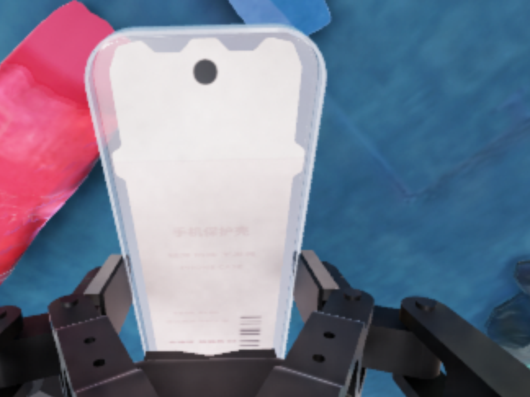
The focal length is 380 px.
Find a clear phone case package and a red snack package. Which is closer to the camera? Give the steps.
Clear phone case package: at (256, 108), depth ≈ 10.9 cm
Red snack package: at (35, 138), depth ≈ 14.9 cm
Comparison: 10.9 < 14.9
Answer: clear phone case package
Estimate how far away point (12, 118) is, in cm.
14.2
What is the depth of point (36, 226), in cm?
19.5
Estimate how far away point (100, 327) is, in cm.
8.8
